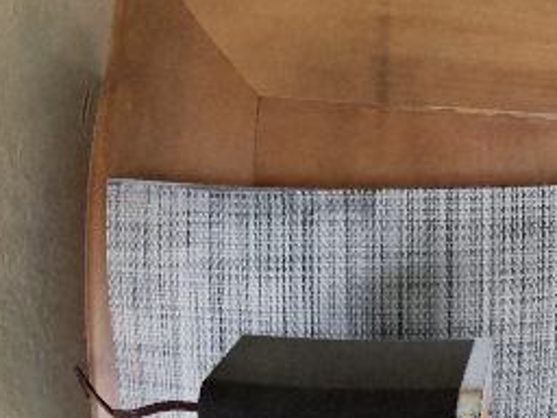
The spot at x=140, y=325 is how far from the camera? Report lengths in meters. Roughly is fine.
0.22 m
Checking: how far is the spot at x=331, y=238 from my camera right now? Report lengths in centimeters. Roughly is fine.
21 cm
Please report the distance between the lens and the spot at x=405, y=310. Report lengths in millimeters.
204 mm
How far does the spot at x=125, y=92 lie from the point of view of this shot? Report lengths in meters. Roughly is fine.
0.23 m
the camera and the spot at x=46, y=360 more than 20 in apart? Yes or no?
no
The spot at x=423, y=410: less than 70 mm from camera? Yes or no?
no
